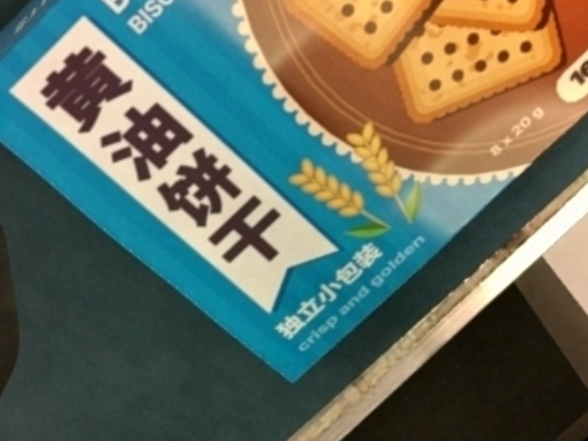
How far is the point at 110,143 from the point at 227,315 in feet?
0.22

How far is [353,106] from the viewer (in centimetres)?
32.1

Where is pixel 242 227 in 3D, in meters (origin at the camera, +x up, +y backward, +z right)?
(-0.002, -0.332, -0.016)

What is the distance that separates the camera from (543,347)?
1.596ft

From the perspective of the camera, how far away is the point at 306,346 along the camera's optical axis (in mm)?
355

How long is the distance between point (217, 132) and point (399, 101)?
54 mm

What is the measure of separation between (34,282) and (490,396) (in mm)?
218

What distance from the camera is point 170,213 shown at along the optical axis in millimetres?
328

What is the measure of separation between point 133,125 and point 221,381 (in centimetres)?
12.9

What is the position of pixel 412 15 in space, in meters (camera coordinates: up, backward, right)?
(0.058, -0.313, 0.034)

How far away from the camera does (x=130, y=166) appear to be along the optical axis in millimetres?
320

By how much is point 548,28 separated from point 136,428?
20.9 cm

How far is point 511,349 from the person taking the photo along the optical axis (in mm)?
503

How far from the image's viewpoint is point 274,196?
12.97 inches

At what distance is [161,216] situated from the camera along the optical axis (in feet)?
1.08

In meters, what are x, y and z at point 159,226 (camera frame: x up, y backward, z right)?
(-0.002, -0.329, -0.040)

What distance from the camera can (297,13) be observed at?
30.7 centimetres

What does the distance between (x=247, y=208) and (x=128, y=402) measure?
0.11 meters
